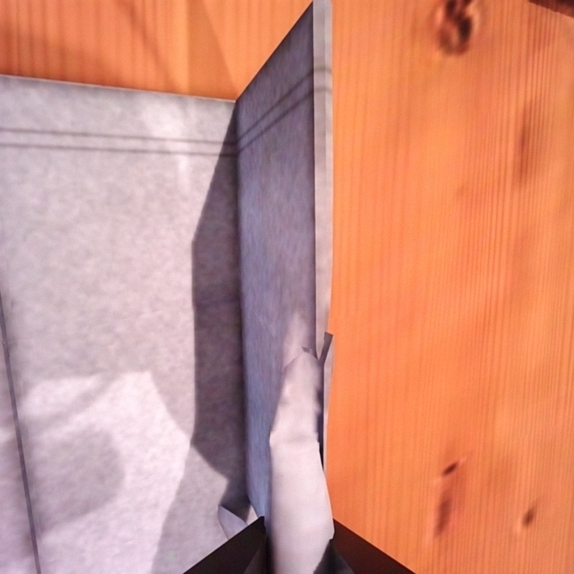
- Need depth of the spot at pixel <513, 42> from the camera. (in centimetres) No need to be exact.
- 26 cm.
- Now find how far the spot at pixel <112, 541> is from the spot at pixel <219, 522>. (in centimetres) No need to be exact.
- 4 cm.
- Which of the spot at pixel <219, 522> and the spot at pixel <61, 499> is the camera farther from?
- The spot at pixel <219, 522>.
